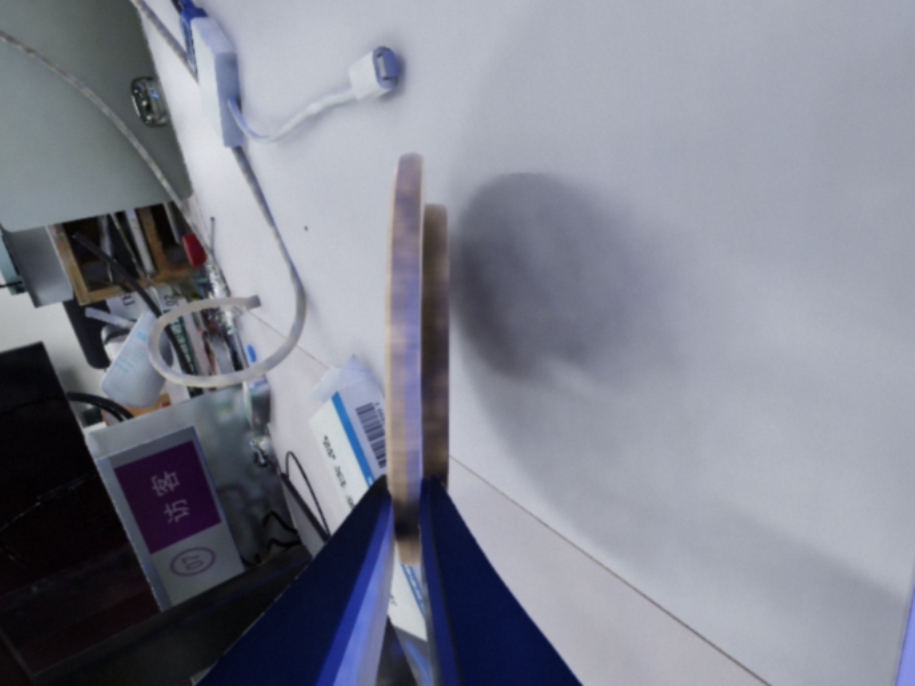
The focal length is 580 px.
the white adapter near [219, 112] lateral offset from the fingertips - Left: 12 centimeters
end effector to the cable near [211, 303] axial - 28 centimeters
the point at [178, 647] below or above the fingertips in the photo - Below
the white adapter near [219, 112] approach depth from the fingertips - 27 centimeters
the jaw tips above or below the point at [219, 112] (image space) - Below
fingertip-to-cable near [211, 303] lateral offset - Left: 16 centimeters
